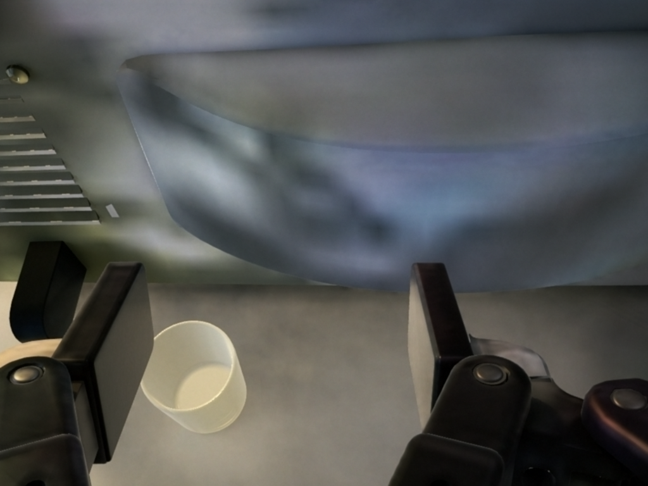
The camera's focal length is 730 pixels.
Question: How much more distant from the viewpoint is the surface at (228, 264) than the surface at (33, 485)?
Answer: 22.8 cm

Question: So how far is the small translucent cup @ (209, 387) from the surface at (228, 264)?
Answer: 5.7 cm

Question: Order the small translucent cup @ (209, 387) and the surface at (547, 483) by distance to the camera: which is closest?
Answer: the surface at (547, 483)

Question: The surface at (385, 267) nearer to the lens than the surface at (328, 431)? Answer yes or no.
Answer: yes

